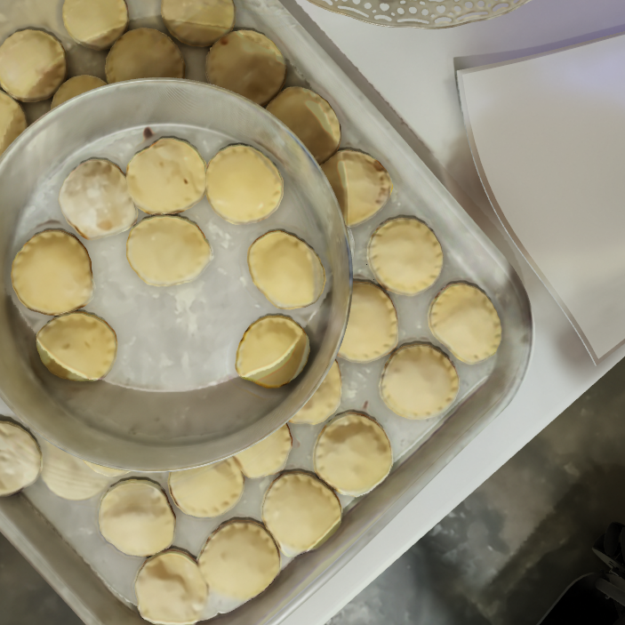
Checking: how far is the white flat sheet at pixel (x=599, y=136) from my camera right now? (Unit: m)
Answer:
0.543 metres
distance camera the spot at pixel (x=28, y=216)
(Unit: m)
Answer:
0.498 metres
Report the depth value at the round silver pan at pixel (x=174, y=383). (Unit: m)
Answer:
0.497 metres
